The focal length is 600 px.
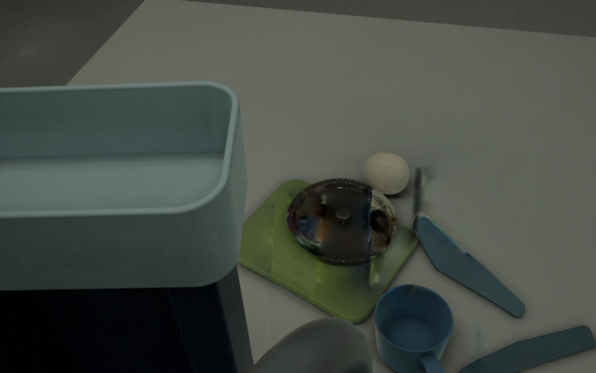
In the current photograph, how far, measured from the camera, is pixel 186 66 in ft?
2.461

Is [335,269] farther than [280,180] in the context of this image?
No

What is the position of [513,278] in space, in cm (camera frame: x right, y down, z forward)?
(17.8, 7.6, 49.7)

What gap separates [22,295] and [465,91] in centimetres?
56.6

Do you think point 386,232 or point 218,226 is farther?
point 386,232

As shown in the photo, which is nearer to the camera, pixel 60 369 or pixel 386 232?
pixel 60 369

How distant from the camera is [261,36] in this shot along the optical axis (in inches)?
31.21

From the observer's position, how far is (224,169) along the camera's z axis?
0.143 m

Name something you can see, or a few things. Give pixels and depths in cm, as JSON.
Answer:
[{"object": "blue mug", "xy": [415, 324], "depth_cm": 46.8}, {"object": "blue utensil", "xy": [427, 231], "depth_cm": 53.3}, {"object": "shiny pot lid", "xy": [334, 205], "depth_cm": 54.7}, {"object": "cream rounded toy", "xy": [394, 170], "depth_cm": 54.3}, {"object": "blue toy knife", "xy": [531, 351], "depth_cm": 44.5}]

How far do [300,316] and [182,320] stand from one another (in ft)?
1.022

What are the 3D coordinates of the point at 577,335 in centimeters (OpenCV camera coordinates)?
(21.0, 11.2, 45.2)

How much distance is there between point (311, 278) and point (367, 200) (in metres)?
0.099

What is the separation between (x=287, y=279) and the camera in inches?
19.65

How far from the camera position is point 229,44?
78.3 cm

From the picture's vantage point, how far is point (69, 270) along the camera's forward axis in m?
0.150

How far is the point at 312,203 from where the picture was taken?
550 mm

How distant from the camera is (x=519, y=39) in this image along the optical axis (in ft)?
2.471

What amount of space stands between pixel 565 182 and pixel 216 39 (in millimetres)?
464
